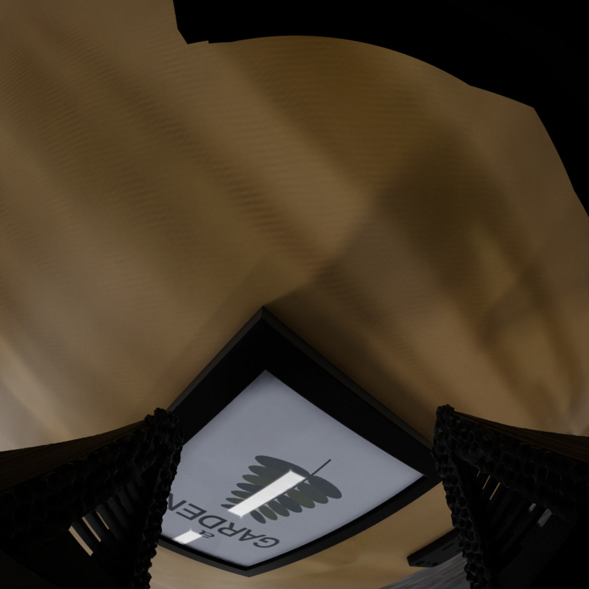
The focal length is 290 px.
Estimate the camera's range to the point at [267, 543]. (in cm) No need to be exact. Just the number.
=> 15
Tell me how far into the scene the point at [306, 401] sits, measured from the camera. (in cm) No need to be exact. Just the number.
=> 12
What's the z-distance of the point at [244, 507] from the camera in cm? No need to be exact. Just the number.
=> 14
From where this photo was taken, how far away is the point at [451, 466] in cm? No need to be exact. Just the number.
=> 8
In the actual world, the point at [451, 466] is how far from the point at [267, 543] in cm? No need to be exact. Just the number.
=> 16
Who's farther from the camera here, the point at [199, 503] or the point at [524, 82]?
=> point at [199, 503]
Give me the depth of the point at [226, 491]. (in cm) No need to be exact. Just the number.
=> 13
